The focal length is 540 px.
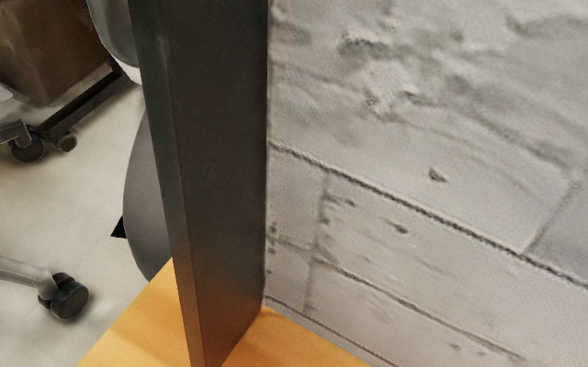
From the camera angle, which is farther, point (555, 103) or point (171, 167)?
point (171, 167)

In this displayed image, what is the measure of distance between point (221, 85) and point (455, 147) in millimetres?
66

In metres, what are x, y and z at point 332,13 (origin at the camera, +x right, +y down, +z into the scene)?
(0.010, -0.045, 0.142)

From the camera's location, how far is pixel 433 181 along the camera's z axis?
0.533 ft

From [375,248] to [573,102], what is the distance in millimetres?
93

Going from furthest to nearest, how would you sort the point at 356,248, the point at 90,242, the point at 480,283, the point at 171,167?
the point at 90,242
the point at 356,248
the point at 480,283
the point at 171,167

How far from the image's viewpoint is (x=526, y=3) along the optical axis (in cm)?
11.5

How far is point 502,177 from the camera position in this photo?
0.15 metres

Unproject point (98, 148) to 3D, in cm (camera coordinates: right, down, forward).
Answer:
(-40.8, -7.4, 113.6)

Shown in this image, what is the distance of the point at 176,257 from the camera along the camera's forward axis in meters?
0.18

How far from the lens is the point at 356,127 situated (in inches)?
6.49

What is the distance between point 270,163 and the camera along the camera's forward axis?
0.20m

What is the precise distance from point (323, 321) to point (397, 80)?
0.15 meters

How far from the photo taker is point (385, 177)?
0.565 feet

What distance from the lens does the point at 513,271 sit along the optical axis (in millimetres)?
170

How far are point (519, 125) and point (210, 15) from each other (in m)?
0.08

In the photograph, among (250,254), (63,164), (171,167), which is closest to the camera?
(171,167)

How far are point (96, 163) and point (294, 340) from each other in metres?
0.94

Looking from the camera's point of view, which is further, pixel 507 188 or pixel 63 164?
pixel 63 164

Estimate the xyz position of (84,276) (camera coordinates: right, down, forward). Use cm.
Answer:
(-36.1, 16.1, 93.7)

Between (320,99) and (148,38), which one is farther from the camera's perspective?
(320,99)

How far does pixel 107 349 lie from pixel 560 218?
212 millimetres

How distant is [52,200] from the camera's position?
3.418ft
